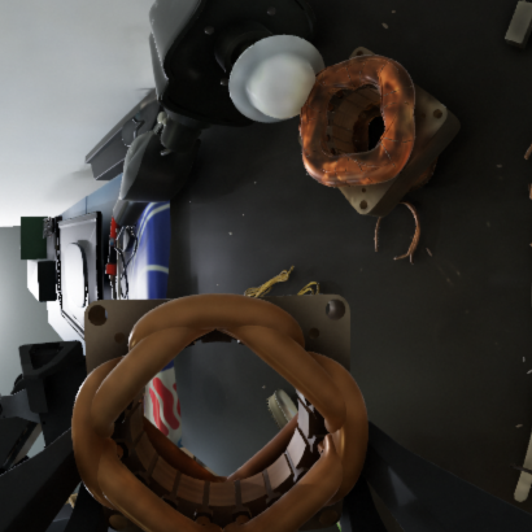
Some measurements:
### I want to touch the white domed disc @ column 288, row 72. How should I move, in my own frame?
right by 3.7 cm; up by 10.8 cm; forward by 13.4 cm

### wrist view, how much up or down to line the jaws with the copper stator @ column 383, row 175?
up by 5.7 cm

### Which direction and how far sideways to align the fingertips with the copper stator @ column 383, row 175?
right by 7.9 cm

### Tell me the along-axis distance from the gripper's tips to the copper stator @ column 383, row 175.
roughly 9.3 cm

